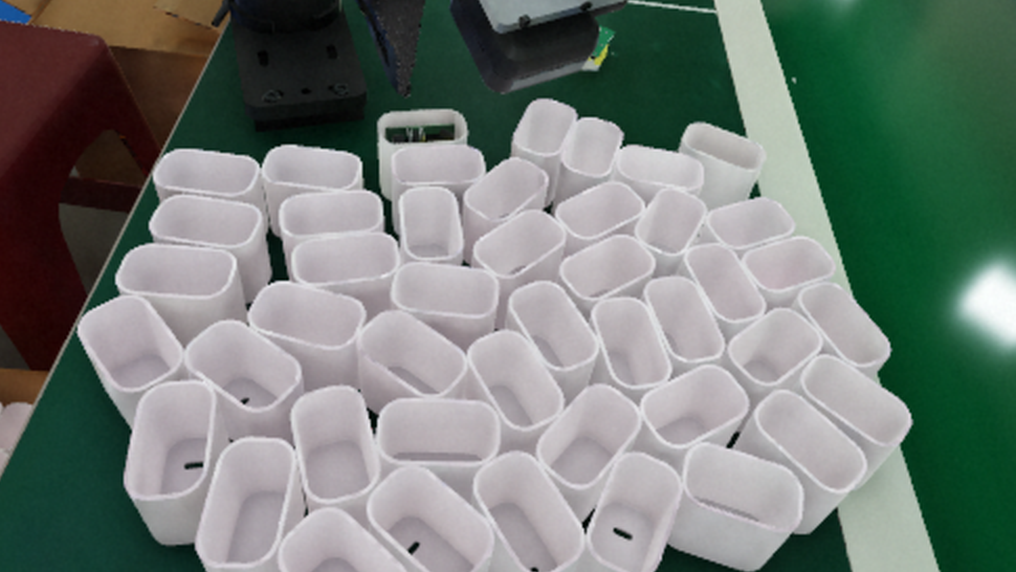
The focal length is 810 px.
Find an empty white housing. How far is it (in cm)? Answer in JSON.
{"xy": [317, 568], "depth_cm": 31.4}
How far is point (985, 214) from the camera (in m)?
0.521
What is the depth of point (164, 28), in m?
1.233
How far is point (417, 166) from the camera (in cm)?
43.3
